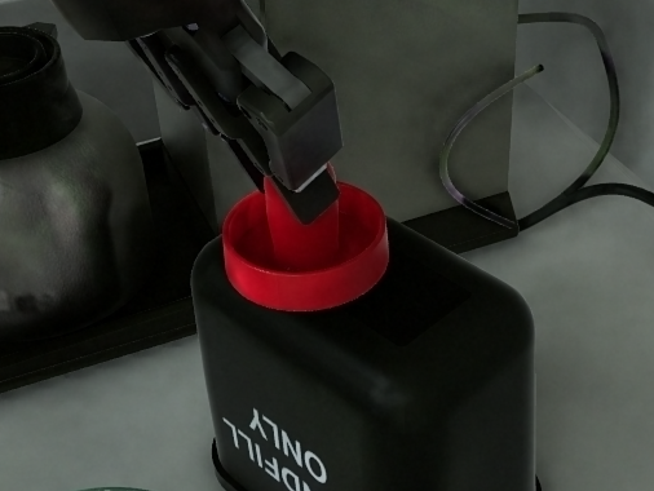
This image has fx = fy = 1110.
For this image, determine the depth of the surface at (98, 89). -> 92.1 centimetres.
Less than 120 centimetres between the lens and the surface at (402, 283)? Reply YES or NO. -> YES.
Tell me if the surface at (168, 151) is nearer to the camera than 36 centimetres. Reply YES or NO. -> NO.
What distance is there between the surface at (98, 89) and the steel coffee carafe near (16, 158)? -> 23.9 centimetres.
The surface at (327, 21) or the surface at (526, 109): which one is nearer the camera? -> The surface at (327, 21).
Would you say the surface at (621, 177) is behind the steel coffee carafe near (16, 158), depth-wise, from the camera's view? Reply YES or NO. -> YES.
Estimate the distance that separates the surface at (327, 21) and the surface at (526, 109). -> 35.8 centimetres.
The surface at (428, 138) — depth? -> 74.4 centimetres.
